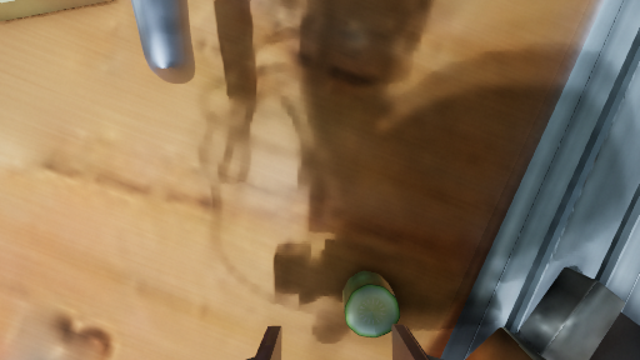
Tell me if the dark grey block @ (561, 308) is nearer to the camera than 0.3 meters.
yes
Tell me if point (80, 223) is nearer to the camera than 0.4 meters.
yes
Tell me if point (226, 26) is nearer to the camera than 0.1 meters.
no
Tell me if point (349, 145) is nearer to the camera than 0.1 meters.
no
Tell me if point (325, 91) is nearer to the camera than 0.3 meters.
yes
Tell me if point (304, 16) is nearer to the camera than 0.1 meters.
no
